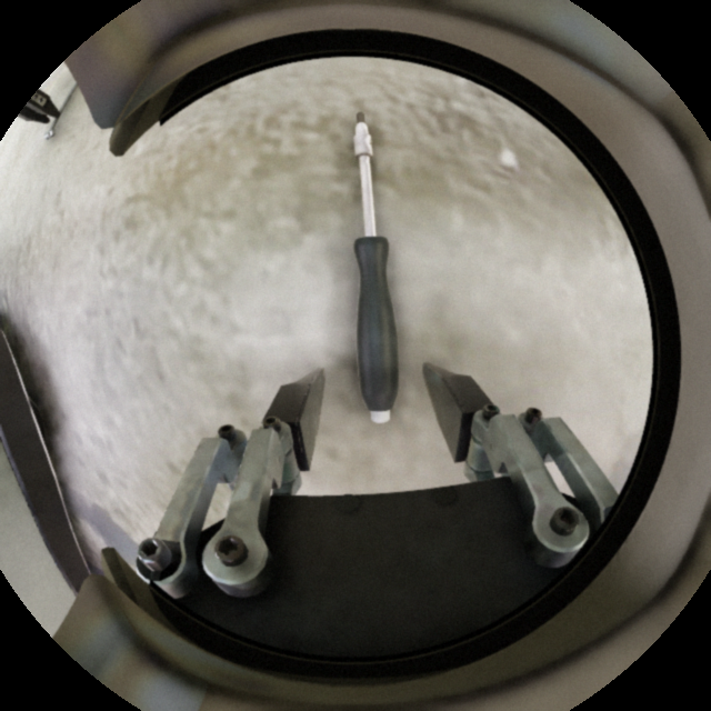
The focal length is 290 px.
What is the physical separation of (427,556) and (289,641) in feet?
0.08

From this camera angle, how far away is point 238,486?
0.05m

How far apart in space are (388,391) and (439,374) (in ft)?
0.12

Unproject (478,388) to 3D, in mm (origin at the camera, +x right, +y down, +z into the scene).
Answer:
(44, 12, 96)

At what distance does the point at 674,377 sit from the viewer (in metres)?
0.009

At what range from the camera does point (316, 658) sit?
0.9 centimetres

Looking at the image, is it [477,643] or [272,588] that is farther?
[272,588]

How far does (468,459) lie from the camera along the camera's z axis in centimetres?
8.1

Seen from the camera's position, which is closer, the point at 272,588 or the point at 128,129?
the point at 128,129

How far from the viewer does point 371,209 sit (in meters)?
0.13

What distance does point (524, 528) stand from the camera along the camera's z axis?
39 mm

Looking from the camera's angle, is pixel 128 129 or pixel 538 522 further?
pixel 538 522

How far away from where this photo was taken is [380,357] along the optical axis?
5.40 inches

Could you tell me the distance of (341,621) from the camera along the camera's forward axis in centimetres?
2.8

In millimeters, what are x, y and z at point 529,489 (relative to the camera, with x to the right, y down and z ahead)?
(32, 24, 41)

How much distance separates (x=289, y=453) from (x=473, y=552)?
56 mm

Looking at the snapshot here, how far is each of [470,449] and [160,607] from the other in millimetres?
85

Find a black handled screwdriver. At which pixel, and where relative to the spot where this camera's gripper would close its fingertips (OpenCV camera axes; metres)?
[370, 349], offset (-0.002, -0.010, -0.006)
